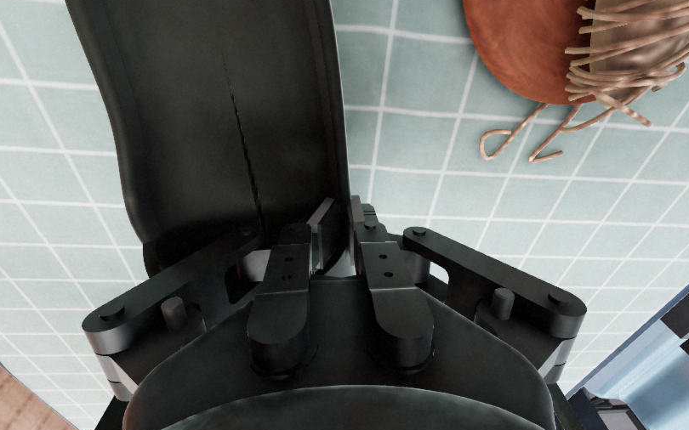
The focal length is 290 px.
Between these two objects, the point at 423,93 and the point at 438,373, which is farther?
the point at 423,93

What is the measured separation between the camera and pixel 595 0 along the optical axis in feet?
0.44

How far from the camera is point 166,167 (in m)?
0.13

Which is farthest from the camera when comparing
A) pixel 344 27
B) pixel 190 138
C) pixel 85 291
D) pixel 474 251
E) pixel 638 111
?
pixel 85 291

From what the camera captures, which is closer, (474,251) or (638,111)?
(474,251)

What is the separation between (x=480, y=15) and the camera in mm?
137

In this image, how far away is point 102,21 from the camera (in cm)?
9.1

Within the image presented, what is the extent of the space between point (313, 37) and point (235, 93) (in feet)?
0.13

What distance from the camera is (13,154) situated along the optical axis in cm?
17.9

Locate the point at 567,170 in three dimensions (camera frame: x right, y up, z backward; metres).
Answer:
(0.156, 0.031, -0.197)

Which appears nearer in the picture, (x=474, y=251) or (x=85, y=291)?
(x=474, y=251)

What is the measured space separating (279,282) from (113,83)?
8.9 cm

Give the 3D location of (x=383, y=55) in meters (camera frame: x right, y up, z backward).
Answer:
(0.021, 0.085, -0.153)

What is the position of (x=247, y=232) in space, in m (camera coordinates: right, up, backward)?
(-0.036, -0.006, -0.111)

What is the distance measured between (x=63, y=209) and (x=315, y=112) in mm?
201

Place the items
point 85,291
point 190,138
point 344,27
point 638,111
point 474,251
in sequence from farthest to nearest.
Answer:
point 85,291, point 638,111, point 344,27, point 190,138, point 474,251

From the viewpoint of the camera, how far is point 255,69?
0.373 ft

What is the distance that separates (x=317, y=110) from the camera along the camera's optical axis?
0.12 meters

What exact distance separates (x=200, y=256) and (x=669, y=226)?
0.34m

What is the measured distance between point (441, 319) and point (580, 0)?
16.8 centimetres

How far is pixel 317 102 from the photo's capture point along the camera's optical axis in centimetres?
12.1

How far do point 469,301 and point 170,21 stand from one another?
0.451ft

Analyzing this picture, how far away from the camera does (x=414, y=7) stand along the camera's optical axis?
140mm
